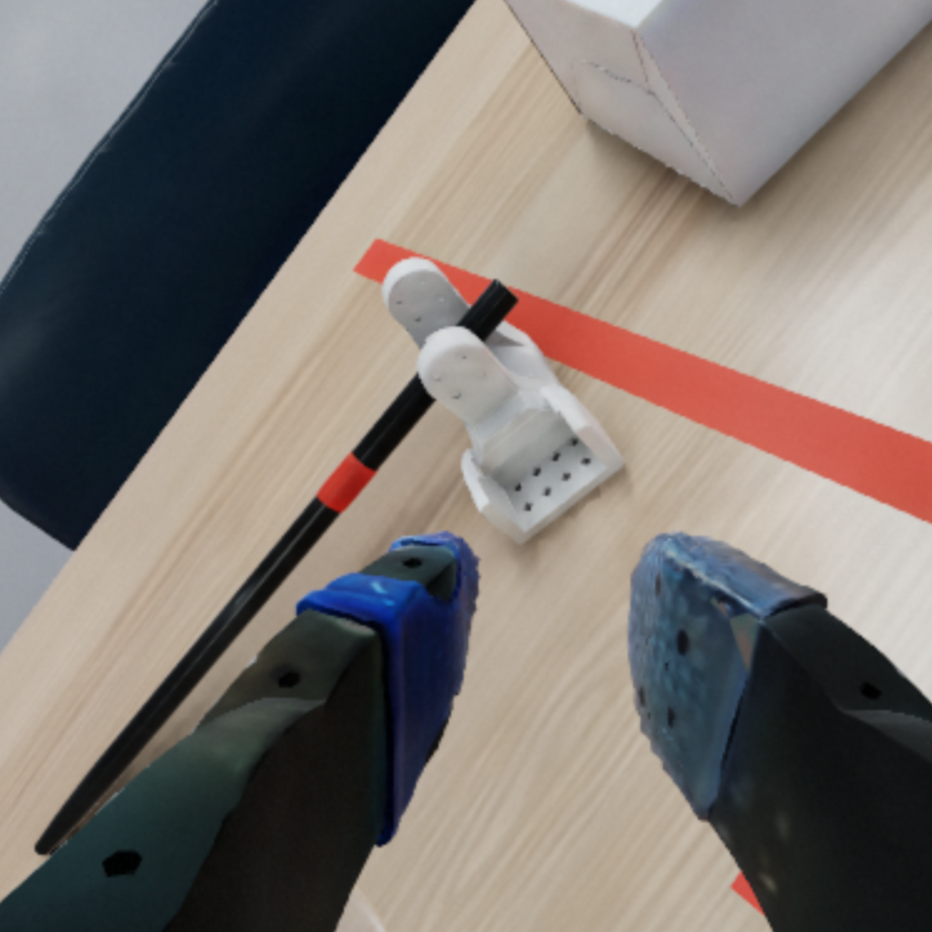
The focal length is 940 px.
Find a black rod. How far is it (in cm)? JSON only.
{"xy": [335, 504], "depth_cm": 33.8}
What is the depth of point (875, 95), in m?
0.307
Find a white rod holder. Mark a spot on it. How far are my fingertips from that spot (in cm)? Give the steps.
Where the fingertips would meet: pixel (548, 544), depth: about 12.3 cm
White rod holder: pixel (494, 394), depth: about 30.0 cm
Forward = object depth - fingertip depth = 30.0 - 12.3 = 17.7 cm
Right of the fingertips: about -0.5 cm
Down from the fingertips: about -4.6 cm
Total distance = sqrt(forward^2 + right^2 + down^2) = sqrt(17.7^2 + (-0.5)^2 + (-4.6)^2) = 18.3 cm
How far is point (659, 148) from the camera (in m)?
0.343
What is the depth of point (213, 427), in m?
0.469
